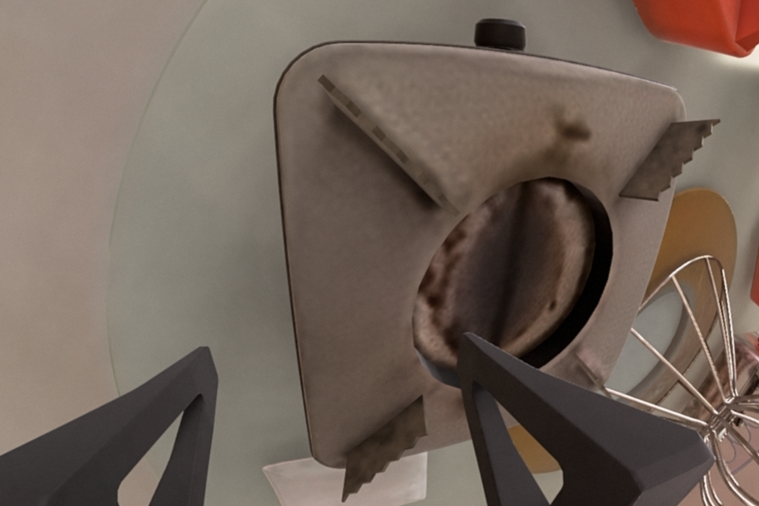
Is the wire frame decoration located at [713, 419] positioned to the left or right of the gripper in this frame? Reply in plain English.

To reach the wire frame decoration located at [713, 419], the hand has to go right.

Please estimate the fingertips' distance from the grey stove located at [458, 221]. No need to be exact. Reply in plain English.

Straight-line range from the fingertips to the grey stove located at [458, 221]: 6 centimetres.

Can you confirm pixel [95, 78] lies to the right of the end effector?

no

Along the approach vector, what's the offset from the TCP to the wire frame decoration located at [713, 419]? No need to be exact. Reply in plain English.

The fingertips would come level with the wire frame decoration located at [713, 419] after a forward move of 4 centimetres.

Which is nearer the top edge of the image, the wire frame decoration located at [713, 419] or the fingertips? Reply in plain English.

The fingertips are closer to the top edge than the wire frame decoration located at [713, 419].

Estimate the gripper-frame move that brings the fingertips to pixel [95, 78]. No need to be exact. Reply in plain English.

The hand-frame displacement from the fingertips to pixel [95, 78] is 11 centimetres left, 9 centimetres up and 9 centimetres forward.

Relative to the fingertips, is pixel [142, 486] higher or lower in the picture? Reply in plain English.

In the picture, pixel [142, 486] appears lower than the fingertips.

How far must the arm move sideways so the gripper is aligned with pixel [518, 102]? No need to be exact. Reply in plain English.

Measured left/right from the fingertips, pixel [518, 102] sits 6 centimetres right.

